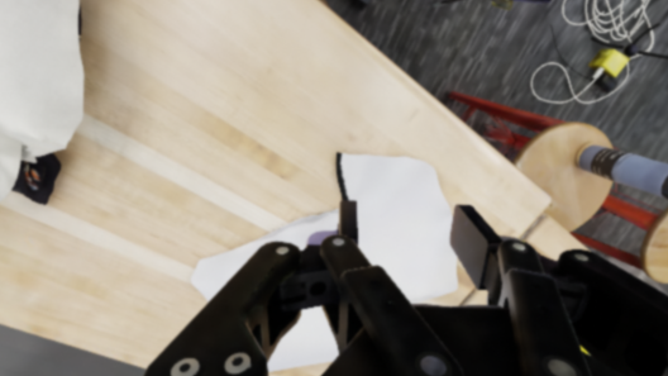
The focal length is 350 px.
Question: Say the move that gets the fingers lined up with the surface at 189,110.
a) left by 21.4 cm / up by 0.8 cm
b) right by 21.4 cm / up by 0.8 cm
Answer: a) left by 21.4 cm / up by 0.8 cm

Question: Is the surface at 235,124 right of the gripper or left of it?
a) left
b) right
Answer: a) left

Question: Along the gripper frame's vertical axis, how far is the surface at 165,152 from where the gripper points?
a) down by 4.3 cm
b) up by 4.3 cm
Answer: a) down by 4.3 cm

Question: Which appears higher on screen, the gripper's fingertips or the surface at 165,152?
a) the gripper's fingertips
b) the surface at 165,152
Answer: b) the surface at 165,152

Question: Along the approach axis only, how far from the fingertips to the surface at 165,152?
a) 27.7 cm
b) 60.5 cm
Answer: a) 27.7 cm

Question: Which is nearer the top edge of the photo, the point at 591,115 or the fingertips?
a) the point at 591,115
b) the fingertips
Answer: a) the point at 591,115

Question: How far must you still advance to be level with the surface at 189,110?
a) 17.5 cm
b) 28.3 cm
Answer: b) 28.3 cm

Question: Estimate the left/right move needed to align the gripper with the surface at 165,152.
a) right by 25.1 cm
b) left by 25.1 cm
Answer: b) left by 25.1 cm

